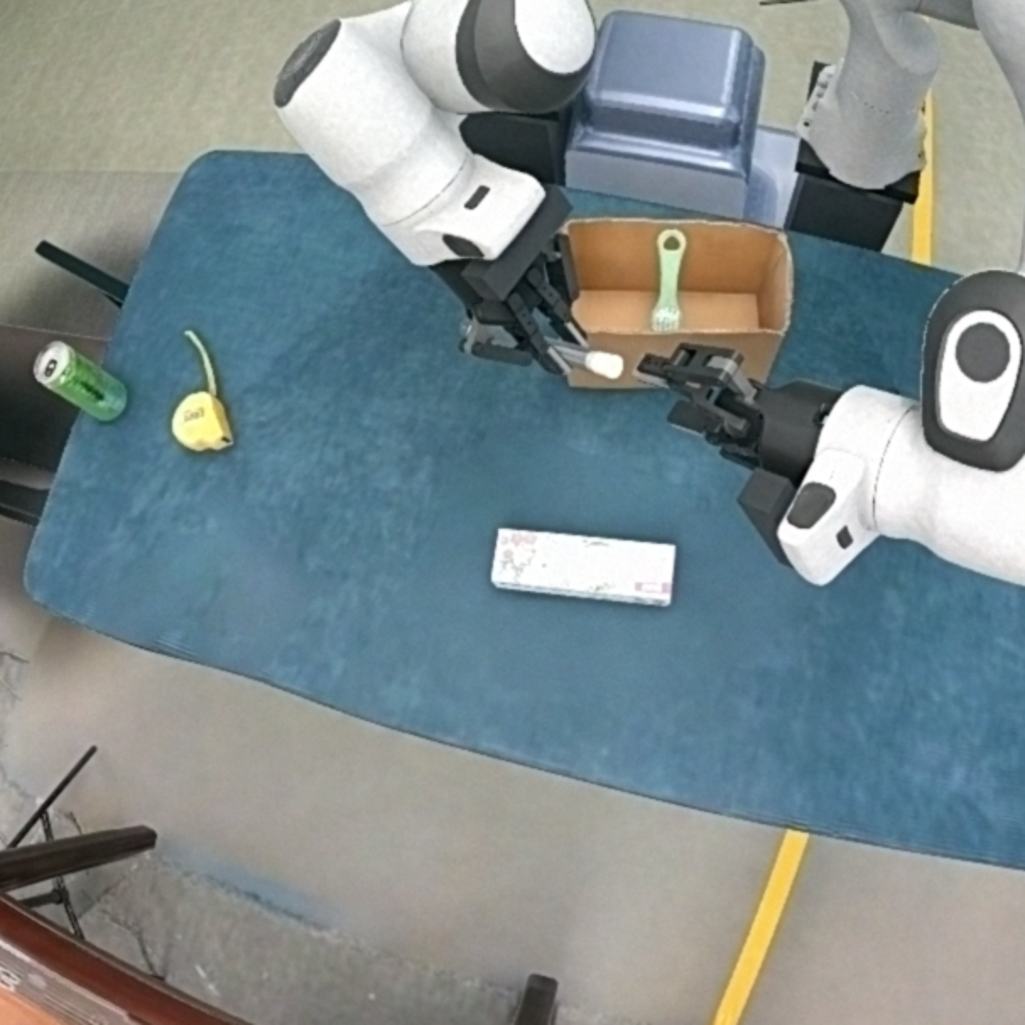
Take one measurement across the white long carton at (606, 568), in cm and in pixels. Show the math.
True size ≈ 19.0 cm
Edges: (494, 558), (673, 575)
Apparent size = √((673 - 494)² + (575 - 558)²) = 180 px
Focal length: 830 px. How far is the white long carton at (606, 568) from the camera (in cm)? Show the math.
Distance from the camera = focal length · true size / apparent size = 830 · 19.0 / 180 = 87.6 cm
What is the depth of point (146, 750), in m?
1.686
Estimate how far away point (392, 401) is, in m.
0.987
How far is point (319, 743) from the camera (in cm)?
164.6
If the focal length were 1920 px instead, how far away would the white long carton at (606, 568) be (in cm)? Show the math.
Distance from the camera = focal length · true size / apparent size = 1920 · 19.0 / 180 = 202.7 cm
